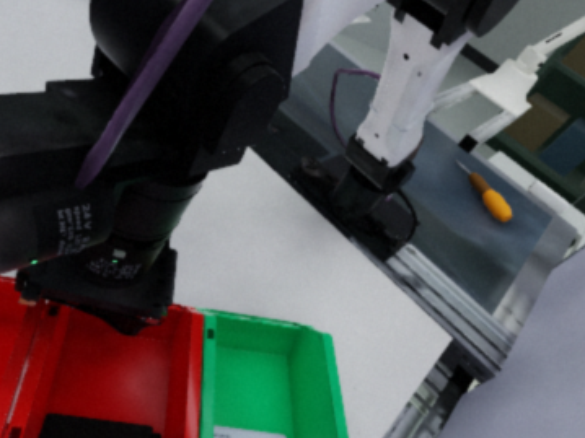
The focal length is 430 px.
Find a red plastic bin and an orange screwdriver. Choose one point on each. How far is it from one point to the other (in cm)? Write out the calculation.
Red plastic bin: at (167, 354), depth ≈ 41.3 cm
Orange screwdriver: at (502, 214), depth ≈ 77.3 cm
Gap in the image plane ≈ 55.9 cm
Depth gap = 77.3 - 41.3 = 36.0 cm
Straight-line distance = sqrt(gap in the image plane^2 + depth gap^2) = sqrt(55.9^2 + 36.0^2) = 66.5 cm
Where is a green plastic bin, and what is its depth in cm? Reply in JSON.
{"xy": [300, 388], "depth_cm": 41.2}
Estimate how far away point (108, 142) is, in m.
0.163
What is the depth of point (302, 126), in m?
0.766
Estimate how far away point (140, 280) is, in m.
0.297
